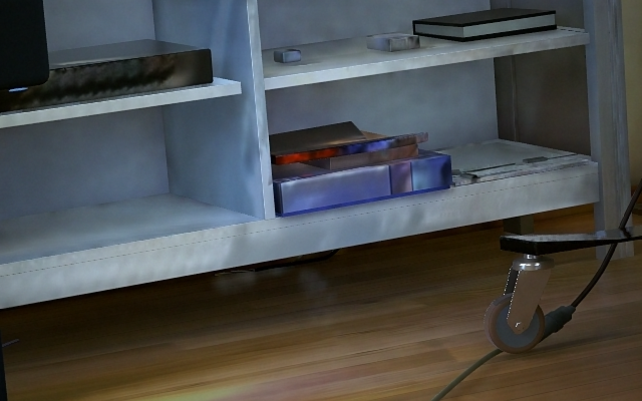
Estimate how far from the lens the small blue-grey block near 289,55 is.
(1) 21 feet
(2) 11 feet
(2)
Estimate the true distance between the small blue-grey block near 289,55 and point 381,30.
1 foot
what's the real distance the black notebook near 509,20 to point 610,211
1 foot
